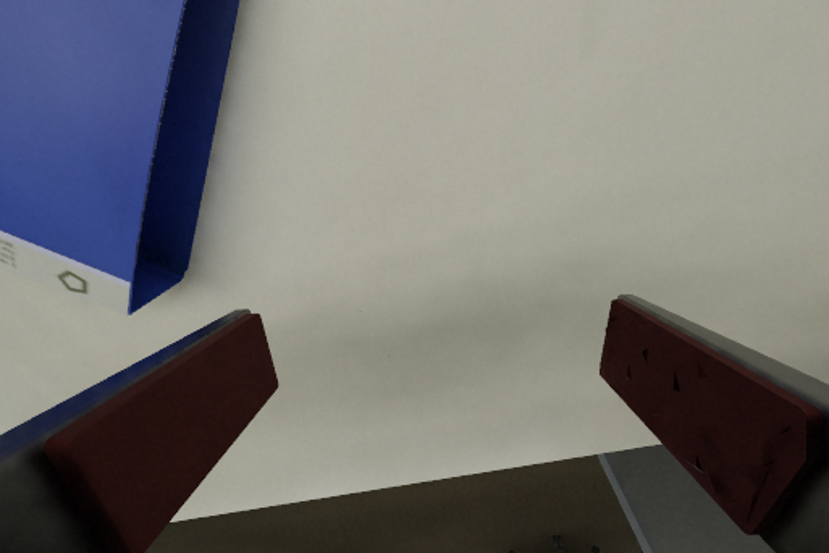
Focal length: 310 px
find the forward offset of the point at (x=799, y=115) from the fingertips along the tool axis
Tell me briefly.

8.8 centimetres along the approach axis.

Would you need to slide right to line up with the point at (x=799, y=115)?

Yes

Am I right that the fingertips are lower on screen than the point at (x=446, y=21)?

Yes.

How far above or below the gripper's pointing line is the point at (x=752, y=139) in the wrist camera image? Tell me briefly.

5.9 centimetres up in the tool frame.

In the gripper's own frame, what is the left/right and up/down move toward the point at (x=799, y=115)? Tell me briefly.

Go 16.3 centimetres right and 6.9 centimetres up.

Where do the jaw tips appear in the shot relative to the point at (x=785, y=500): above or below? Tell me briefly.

The jaw tips appear above the point at (x=785, y=500) in the shot.

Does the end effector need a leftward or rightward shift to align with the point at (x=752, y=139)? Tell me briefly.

Going by the photo, right.

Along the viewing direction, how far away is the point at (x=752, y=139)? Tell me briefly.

14.4 centimetres from the camera.

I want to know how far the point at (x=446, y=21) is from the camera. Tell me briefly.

That's 12.0 centimetres.

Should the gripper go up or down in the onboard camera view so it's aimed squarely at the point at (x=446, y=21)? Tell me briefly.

Up.

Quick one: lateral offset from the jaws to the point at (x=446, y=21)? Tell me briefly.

Something like 0.5 centimetres right.

